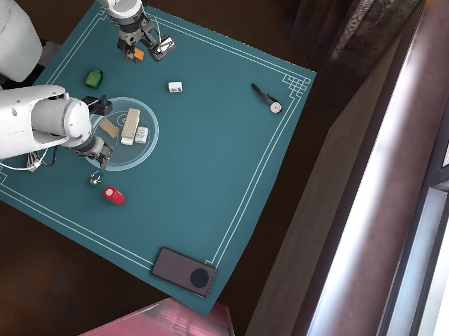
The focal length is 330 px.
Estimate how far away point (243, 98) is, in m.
1.036
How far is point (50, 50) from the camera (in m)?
1.483
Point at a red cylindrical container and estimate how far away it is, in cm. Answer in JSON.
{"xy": [112, 191], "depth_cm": 85.3}
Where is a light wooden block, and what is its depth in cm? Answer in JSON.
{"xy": [130, 126], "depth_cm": 97.2}
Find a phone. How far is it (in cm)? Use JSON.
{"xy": [193, 278], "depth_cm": 86.0}
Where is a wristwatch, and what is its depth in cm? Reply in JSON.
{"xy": [276, 104], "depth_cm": 101.2}
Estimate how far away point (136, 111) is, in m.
0.987
